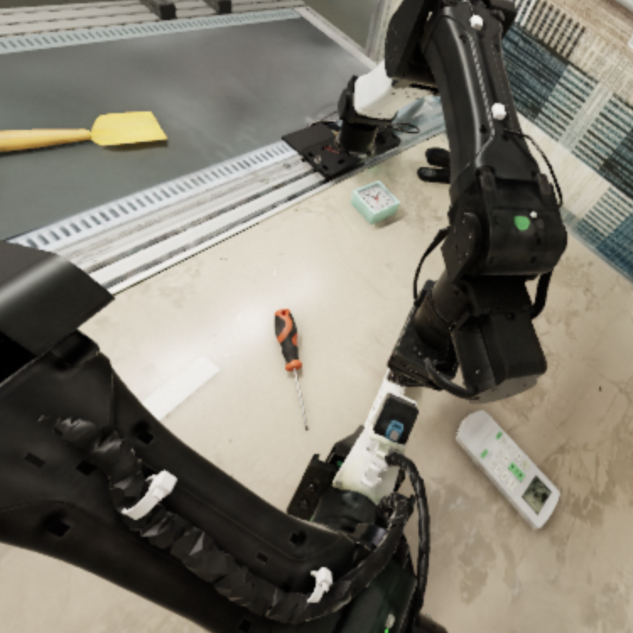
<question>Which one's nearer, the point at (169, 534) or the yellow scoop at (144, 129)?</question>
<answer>point at (169, 534)</answer>
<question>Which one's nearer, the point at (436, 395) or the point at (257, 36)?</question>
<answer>point at (436, 395)</answer>
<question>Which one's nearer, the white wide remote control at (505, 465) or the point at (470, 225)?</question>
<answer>point at (470, 225)</answer>
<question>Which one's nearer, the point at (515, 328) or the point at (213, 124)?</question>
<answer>point at (515, 328)</answer>
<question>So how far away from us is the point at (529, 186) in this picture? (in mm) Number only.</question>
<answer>261</answer>
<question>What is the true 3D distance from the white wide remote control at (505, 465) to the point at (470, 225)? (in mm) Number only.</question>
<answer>349</answer>
